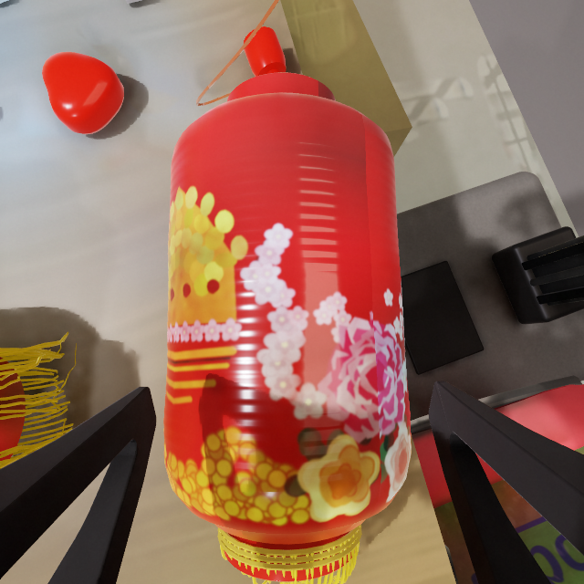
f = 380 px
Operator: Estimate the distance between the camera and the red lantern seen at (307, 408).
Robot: 12.6 centimetres
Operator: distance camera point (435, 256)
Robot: 81.1 centimetres
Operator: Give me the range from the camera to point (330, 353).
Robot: 13.0 centimetres
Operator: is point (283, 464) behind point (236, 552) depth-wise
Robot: no
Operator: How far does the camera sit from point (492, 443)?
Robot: 8.2 centimetres
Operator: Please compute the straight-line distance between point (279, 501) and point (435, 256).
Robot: 76.7 centimetres
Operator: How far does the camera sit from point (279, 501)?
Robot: 12.2 centimetres
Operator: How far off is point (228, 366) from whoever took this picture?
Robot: 13.1 centimetres
